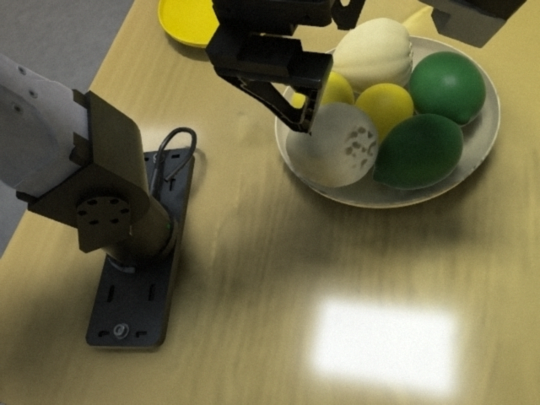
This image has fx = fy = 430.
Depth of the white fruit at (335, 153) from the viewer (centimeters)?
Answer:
32.4 centimetres
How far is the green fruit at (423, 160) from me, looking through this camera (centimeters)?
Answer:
32.4 centimetres
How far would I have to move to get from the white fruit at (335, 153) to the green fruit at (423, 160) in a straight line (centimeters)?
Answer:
6.7 centimetres
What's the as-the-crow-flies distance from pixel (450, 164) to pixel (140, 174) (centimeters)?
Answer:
23.1 centimetres
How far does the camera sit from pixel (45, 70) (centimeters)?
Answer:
189.6 centimetres
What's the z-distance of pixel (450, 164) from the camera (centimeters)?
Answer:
32.9 centimetres
